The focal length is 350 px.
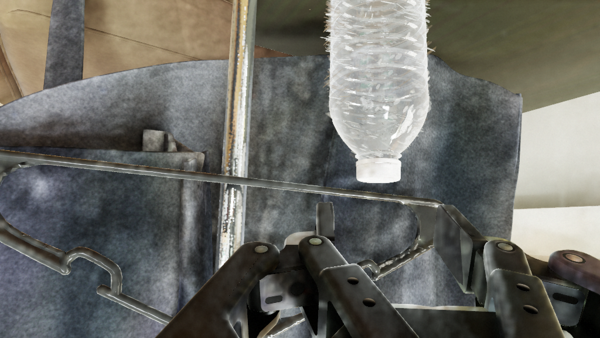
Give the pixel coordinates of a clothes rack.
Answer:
(240,110)

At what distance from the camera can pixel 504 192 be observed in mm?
413

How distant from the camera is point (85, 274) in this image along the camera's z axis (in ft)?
0.921

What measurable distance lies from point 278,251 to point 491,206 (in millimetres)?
375

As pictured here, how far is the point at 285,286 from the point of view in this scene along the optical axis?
0.115 meters

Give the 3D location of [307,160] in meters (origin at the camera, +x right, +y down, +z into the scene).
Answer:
(0.010, -0.010, 0.426)

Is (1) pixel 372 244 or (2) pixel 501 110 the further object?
(2) pixel 501 110

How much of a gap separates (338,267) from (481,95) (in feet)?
1.365

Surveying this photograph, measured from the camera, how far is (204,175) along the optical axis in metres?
0.278

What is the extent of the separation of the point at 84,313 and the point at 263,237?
0.189m

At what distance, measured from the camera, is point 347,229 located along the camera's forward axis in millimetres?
334

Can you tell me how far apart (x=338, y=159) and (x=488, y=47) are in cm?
26.1

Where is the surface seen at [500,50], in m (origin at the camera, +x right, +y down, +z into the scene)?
(0.253, -0.150, 0.440)

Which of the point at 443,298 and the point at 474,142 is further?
the point at 474,142

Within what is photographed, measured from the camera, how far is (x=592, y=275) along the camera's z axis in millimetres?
102

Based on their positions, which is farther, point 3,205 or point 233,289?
point 3,205

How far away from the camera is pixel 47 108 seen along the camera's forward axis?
33.2 cm

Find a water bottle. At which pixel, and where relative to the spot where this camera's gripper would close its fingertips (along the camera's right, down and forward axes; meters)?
[374,84], offset (0.004, -0.073, 0.036)

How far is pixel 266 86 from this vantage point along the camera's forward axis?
0.433 metres

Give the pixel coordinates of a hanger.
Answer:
[426, 212]
